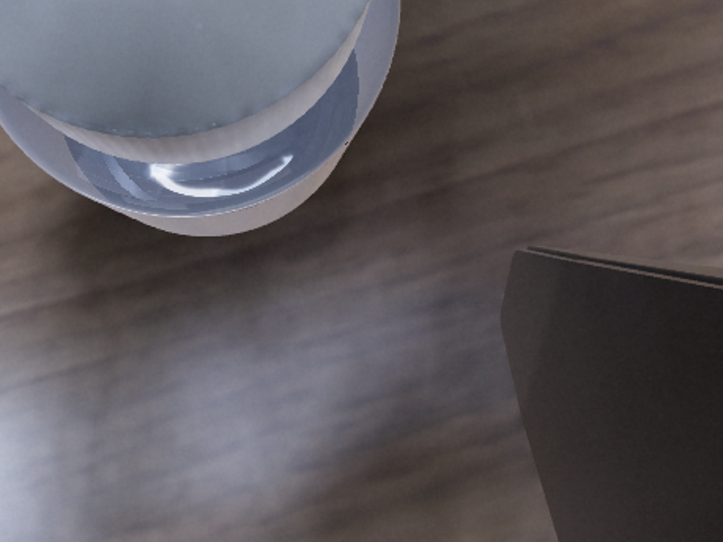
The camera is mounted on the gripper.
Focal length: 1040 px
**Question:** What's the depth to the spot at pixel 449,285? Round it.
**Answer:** 0.16 m

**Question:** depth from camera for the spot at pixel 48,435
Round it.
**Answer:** 0.15 m

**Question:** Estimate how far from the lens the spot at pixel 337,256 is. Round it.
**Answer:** 0.16 m

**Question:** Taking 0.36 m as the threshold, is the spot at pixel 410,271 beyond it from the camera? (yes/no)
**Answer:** No

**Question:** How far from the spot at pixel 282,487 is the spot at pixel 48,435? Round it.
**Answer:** 0.04 m

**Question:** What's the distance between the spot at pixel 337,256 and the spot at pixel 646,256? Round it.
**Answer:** 0.05 m

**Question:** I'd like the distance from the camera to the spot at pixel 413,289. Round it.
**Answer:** 0.16 m

